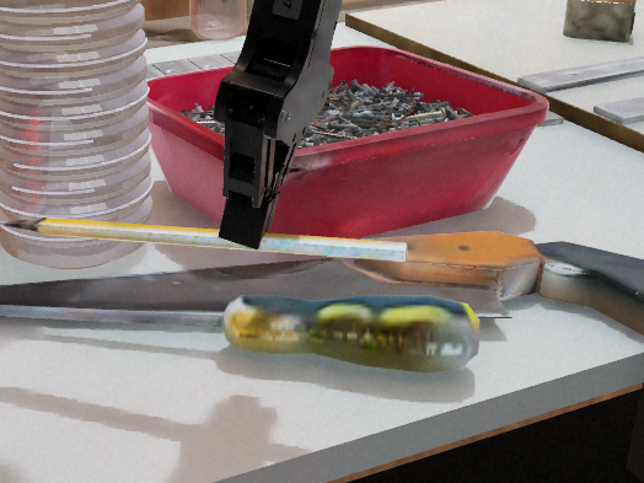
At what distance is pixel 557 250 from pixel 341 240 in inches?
6.88

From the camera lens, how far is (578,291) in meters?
0.550

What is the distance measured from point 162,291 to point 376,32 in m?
0.534

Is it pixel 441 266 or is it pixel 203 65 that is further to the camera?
pixel 203 65

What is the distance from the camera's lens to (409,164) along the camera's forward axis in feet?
1.966

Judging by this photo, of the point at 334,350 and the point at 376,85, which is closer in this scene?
the point at 334,350

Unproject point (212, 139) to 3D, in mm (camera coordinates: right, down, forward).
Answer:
(-60, -55, 569)

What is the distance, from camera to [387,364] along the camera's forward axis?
480mm

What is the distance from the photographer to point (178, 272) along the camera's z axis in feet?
1.821

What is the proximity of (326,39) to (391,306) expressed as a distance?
0.127 m

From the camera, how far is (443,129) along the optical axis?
0.593 meters

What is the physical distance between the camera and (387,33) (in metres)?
0.990

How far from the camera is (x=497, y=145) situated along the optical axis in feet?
2.057

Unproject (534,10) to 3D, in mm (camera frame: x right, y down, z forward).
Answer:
(206, -226, 1067)

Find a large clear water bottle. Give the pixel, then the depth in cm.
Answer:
(48, 59), 50.6 cm

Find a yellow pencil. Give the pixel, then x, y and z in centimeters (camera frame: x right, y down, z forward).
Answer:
[293,246], at (-1.2, 0.2, 43.2)

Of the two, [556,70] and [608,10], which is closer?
[556,70]

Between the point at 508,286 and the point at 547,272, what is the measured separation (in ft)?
0.070

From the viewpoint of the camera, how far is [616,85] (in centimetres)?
85.2
